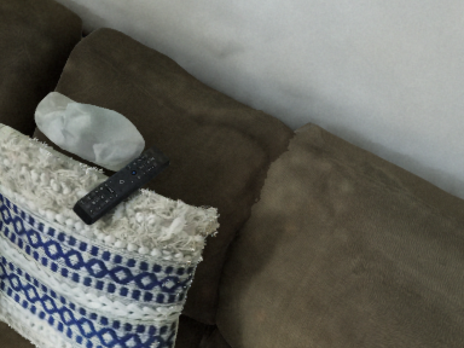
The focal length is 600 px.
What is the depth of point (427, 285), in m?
1.01
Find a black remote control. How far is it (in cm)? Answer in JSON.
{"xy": [94, 207], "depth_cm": 99.5}
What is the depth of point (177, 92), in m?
1.22
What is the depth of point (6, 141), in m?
1.05
